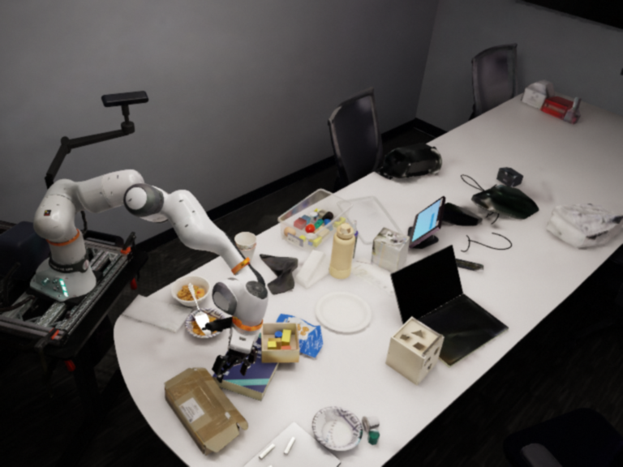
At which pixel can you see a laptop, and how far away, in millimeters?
(448, 319), 2243 millimeters

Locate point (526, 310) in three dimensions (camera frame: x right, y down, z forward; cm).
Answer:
(88.4, 31.8, 233.4)

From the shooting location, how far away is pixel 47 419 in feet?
8.639

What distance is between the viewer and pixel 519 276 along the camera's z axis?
250.5 cm

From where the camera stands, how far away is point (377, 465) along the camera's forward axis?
1748mm

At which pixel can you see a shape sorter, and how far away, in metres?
(428, 344), 1.972 metres

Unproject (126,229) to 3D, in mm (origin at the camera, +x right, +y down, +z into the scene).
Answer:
(-1101, -27, 3392)

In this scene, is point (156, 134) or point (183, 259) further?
point (183, 259)

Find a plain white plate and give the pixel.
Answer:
(337, 312)

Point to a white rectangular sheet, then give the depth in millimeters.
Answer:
(157, 309), 2178 millimeters

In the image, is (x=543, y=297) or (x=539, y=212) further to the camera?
(x=539, y=212)

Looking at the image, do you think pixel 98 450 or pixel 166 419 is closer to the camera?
pixel 166 419

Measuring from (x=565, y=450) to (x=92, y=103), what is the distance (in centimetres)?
263.5

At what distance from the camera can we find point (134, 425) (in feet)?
8.668

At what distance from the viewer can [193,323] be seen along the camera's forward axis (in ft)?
6.976

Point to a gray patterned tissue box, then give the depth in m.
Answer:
(391, 253), 2.403 m

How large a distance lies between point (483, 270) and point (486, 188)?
0.720 metres

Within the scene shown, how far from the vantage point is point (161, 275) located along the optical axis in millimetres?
3448

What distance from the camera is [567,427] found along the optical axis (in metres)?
2.279

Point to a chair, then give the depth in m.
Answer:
(352, 160), 3.193 m

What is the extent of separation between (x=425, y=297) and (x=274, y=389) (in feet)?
2.338

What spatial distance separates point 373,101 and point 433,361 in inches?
68.20

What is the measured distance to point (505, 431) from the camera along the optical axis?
2757 mm
